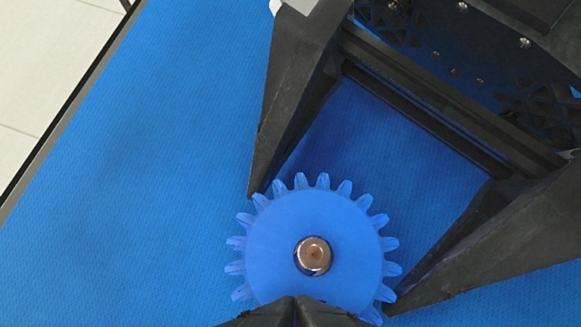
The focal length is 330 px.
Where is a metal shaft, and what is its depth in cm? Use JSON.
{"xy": [314, 253], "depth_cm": 12.2}
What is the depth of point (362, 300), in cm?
11.7
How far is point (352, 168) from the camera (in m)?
0.18
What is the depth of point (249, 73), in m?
0.20
